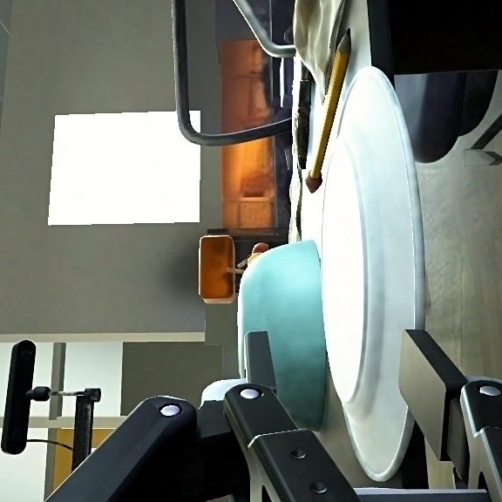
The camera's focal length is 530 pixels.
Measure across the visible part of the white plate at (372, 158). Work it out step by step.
True size ~ 18.2 cm
Edge pixels: (373, 66), (373, 479)
Apparent size = 479 - 66 = 413 px
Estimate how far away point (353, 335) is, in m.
0.226
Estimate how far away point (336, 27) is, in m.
0.321
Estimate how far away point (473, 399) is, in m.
0.117
